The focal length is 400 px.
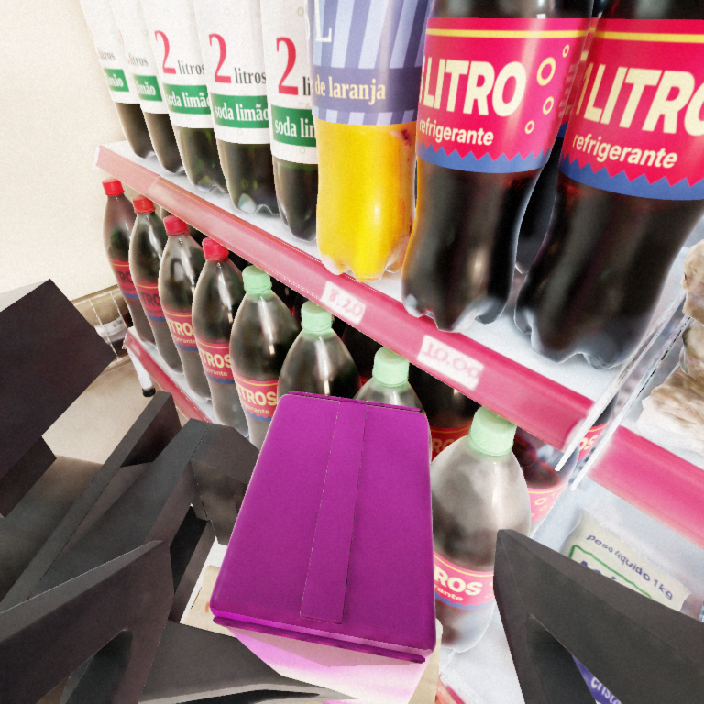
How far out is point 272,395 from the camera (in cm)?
49.1

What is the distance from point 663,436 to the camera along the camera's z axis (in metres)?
0.213

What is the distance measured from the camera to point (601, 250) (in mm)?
213

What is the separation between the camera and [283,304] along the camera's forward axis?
467 mm

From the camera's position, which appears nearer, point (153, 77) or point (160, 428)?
point (160, 428)

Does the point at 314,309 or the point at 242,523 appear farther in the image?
the point at 314,309

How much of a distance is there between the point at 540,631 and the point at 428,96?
0.239 m

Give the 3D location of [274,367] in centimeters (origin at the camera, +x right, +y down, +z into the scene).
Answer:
(-9.1, 1.8, 46.6)

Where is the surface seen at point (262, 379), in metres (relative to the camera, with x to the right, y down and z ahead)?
(-0.107, 0.033, 0.473)

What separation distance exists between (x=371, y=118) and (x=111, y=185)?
586 millimetres

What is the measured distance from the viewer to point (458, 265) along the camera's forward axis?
25.5 centimetres

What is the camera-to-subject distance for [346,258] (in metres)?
0.331

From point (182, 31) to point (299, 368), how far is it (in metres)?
0.359

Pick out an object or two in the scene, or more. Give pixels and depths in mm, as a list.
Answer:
- purple drink pack [328,499]: 80 mm
- large cola bottle [464,186]: 226 mm

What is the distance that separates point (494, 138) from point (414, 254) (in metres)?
0.087

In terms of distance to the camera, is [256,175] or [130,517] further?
[256,175]

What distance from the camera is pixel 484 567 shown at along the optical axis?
30.8 centimetres

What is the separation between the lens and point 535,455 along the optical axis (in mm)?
351
